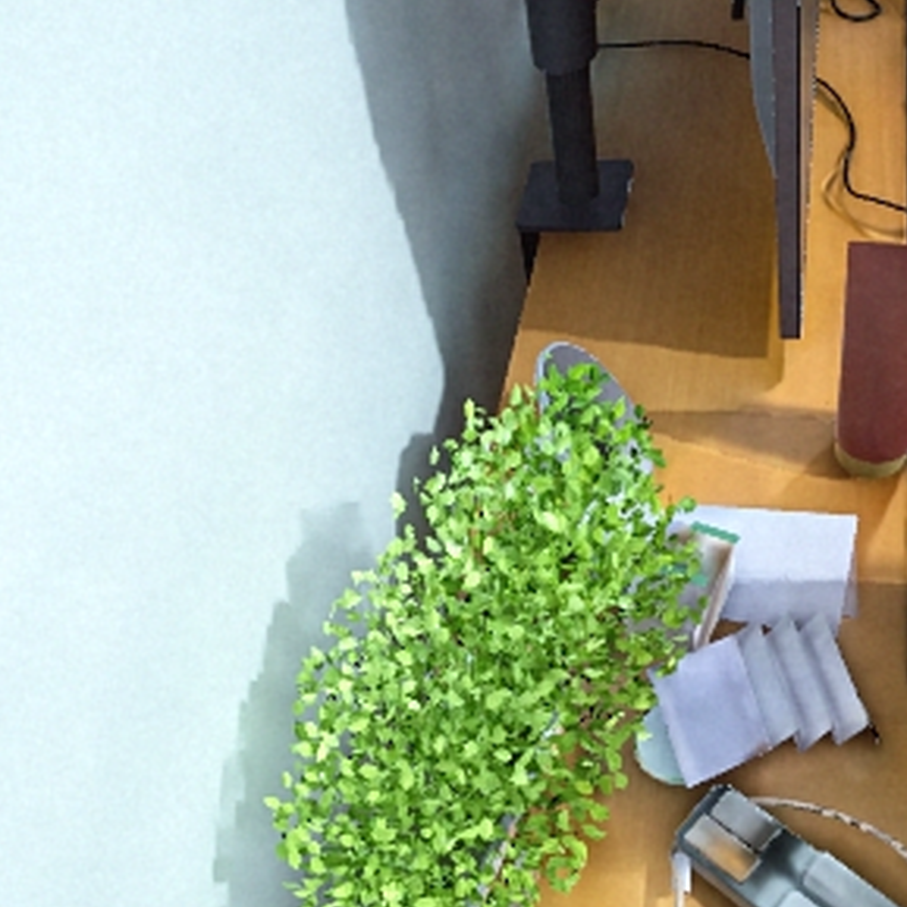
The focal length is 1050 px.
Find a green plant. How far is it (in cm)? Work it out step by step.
Pixel: (456, 808)
Opposite edges: (336, 624), (620, 761)
Span in the image = √((620 - 336)² + (761 - 624)²) = 315 px
True span ≈ 15.2 cm
Depth = focal length · true span / span in the image = 1050 · 15.2 / 315 = 50.7 cm
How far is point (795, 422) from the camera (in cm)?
70.0
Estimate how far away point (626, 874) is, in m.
0.57
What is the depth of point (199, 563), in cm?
51.2
